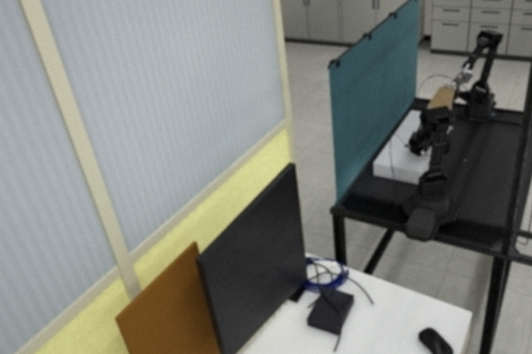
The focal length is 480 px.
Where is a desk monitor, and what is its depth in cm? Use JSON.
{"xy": [266, 248], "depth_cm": 139.7}
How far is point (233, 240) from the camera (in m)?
1.23
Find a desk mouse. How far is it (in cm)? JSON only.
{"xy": [432, 335], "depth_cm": 145.0}
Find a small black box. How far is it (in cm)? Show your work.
Position in the image: (322, 319)
Edges: (315, 303), (346, 317)
Size in pixels = sqrt((346 - 315)**2 + (317 - 303)**2) = 34 px
Physical size ~ 11.2 cm
Distance from the camera = focal length * physical size / size in pixels = 480 * 11.2 / 34 = 158.1 cm
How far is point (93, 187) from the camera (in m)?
1.06
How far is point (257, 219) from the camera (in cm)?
132.0
